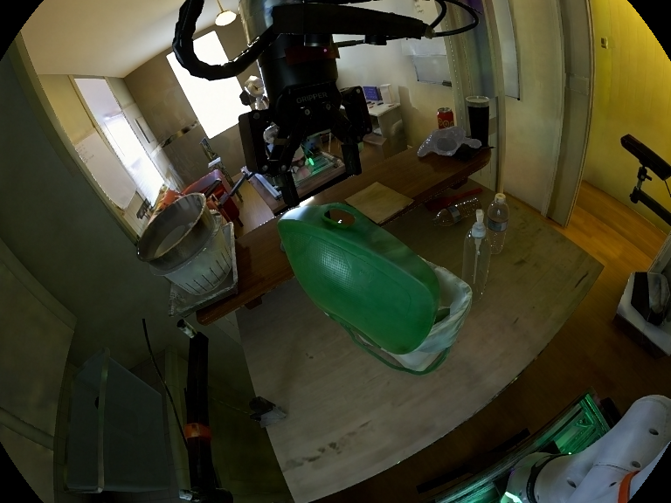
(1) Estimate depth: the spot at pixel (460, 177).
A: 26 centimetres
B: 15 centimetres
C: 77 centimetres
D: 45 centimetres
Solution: C
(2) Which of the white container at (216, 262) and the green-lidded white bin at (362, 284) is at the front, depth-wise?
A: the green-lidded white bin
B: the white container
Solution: A
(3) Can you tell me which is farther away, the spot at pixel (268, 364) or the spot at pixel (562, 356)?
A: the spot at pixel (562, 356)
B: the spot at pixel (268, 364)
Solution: A
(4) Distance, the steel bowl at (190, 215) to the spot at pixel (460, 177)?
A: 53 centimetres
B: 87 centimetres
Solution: B
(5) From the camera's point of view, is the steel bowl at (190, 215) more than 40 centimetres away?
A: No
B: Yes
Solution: B
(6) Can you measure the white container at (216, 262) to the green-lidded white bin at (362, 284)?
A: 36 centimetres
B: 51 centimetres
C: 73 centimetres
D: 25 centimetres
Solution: B
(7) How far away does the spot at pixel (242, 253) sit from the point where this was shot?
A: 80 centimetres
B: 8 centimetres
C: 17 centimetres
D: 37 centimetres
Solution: A
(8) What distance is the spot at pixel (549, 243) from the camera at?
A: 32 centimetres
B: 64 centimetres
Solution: B
